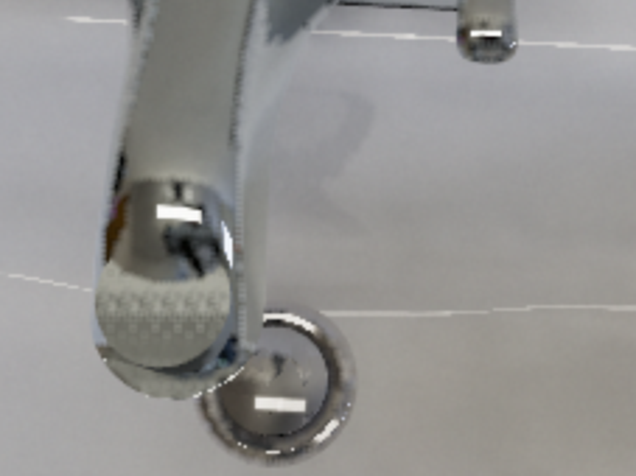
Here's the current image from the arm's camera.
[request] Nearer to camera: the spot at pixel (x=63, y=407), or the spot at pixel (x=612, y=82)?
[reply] the spot at pixel (x=612, y=82)
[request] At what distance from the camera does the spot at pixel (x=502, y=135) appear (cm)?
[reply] about 30.8 centimetres
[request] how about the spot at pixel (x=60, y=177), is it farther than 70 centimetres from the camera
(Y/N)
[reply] N
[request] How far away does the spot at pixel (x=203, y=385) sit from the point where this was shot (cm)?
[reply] about 20.9 centimetres
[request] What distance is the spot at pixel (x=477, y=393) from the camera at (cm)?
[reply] about 38.8 centimetres
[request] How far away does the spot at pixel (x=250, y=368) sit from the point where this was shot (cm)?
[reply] about 39.0 centimetres
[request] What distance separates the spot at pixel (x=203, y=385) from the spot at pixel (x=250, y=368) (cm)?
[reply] about 18.1 centimetres
